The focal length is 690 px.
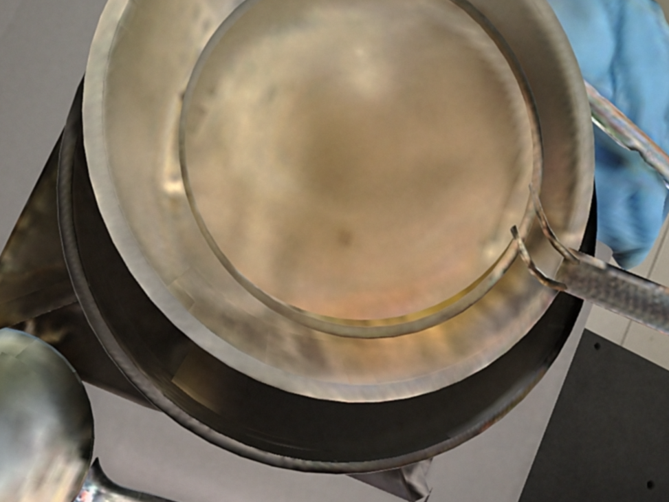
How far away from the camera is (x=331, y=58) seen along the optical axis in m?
0.375

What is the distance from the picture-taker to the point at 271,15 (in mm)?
361

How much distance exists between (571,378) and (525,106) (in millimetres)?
631

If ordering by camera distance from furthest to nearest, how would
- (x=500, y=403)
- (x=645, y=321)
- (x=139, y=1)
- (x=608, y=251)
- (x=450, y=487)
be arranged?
(x=608, y=251) > (x=450, y=487) > (x=500, y=403) > (x=645, y=321) > (x=139, y=1)

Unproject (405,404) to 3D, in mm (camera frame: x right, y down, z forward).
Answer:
(39, 84, 381)

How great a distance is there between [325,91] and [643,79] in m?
0.244

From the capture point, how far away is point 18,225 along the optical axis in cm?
39.7

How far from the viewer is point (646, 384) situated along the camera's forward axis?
3.059 feet

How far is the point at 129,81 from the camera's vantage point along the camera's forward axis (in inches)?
12.07

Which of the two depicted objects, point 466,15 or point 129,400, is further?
point 129,400

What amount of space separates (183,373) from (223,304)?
5.3 centimetres

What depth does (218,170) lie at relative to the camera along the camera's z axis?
353 millimetres

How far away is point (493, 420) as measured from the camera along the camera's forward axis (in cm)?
35.2

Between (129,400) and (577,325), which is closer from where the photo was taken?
(129,400)

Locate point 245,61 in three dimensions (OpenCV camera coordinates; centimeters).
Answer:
(-4.6, -9.9, 36.2)

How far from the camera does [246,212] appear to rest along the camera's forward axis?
35.4cm

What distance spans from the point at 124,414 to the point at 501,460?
0.806ft
